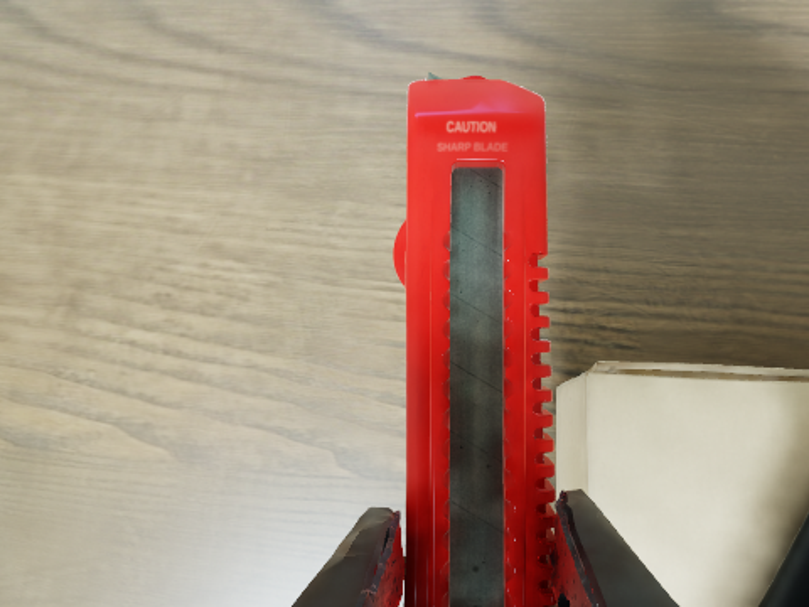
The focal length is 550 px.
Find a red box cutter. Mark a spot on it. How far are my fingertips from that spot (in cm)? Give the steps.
Where the fingertips would meet: pixel (479, 531), depth: about 9.0 cm
Red box cutter: pixel (481, 543), depth: about 9.1 cm
Forward = object depth - fingertip depth = 9.1 - 9.0 = 0.1 cm
Right of the fingertips: about 0.0 cm
Down from the fingertips: about 0.2 cm
Total distance = sqrt(forward^2 + right^2 + down^2) = sqrt(0.1^2 + 0.0^2 + 0.2^2) = 0.2 cm
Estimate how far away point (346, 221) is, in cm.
27.7
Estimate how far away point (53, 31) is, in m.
0.31
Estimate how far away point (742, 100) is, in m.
0.27
